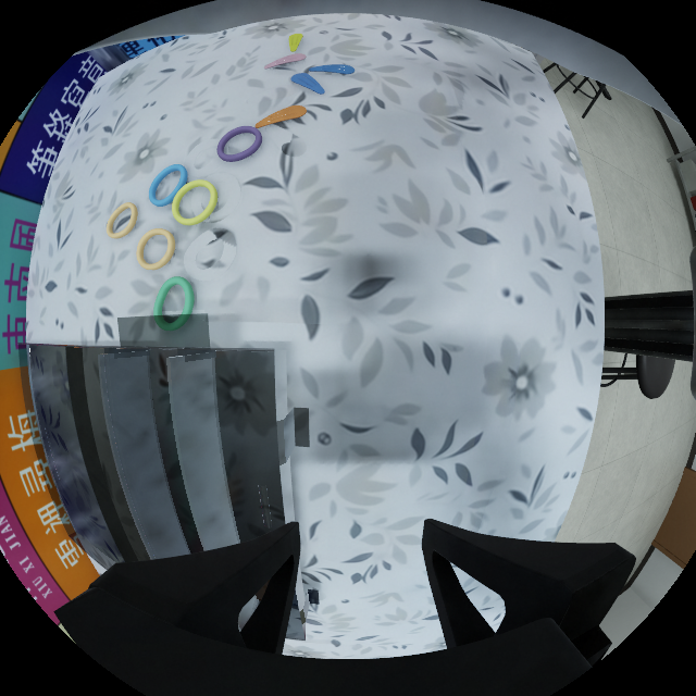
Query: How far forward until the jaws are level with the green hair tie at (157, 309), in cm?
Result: 8.7 cm
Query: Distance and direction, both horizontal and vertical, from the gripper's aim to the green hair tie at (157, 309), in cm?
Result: 15.6 cm to the left; 10.7 cm up
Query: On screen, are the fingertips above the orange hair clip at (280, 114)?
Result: no
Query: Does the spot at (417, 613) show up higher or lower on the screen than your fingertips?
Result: lower
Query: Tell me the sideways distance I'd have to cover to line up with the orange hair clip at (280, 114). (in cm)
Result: 6.3 cm to the left
